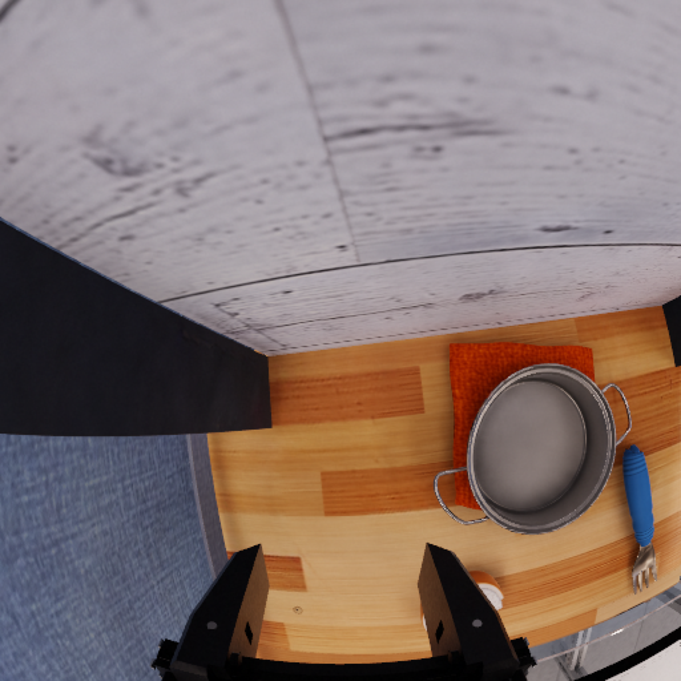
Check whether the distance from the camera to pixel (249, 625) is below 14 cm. yes
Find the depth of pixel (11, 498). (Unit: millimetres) It's 75 mm away.
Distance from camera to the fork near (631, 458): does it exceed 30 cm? no
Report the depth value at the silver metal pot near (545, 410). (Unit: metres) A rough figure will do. About 0.19 m.
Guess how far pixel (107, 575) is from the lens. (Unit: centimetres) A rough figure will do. It's about 11 cm away.
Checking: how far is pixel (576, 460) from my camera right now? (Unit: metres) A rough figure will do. About 0.18 m from the camera.
